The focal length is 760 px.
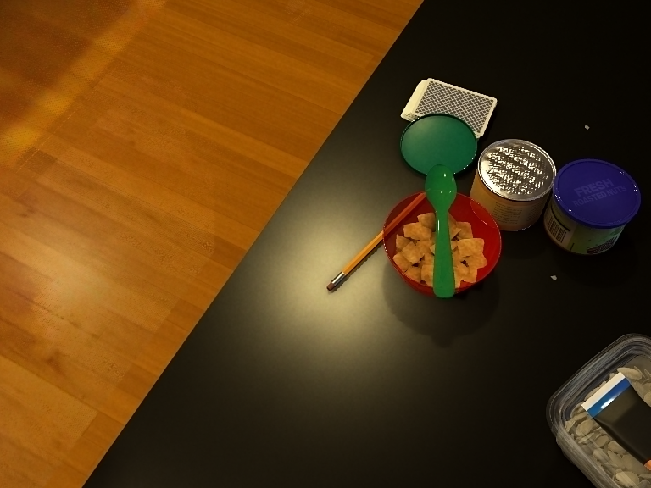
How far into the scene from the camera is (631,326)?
789mm

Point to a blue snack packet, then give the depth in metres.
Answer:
[624, 418], 0.649 metres

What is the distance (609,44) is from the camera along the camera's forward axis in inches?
39.76

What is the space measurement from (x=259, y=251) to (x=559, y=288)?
0.326 meters

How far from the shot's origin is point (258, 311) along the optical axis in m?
0.798

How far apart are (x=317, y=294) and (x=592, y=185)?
0.313 metres

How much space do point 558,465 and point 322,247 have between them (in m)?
0.326

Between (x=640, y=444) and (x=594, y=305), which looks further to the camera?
(x=594, y=305)

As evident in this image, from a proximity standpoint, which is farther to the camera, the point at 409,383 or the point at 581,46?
the point at 581,46

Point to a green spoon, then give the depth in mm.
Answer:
[444, 193], 816 mm

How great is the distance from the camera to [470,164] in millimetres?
902

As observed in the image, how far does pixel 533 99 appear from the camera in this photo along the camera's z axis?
0.957m

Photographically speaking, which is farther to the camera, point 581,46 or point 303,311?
point 581,46

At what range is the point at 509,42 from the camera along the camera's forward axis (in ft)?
3.319

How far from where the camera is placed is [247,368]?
0.763m

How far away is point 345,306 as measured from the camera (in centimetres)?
80.1

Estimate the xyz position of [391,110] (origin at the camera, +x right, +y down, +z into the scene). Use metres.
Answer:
(0.082, -0.166, 0.947)

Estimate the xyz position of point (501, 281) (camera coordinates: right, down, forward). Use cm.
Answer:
(18.9, 4.0, 81.7)

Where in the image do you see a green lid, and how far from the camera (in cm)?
[428, 137], 90.8 cm

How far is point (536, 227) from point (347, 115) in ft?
0.880

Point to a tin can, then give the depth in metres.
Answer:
(495, 203), 0.817 metres
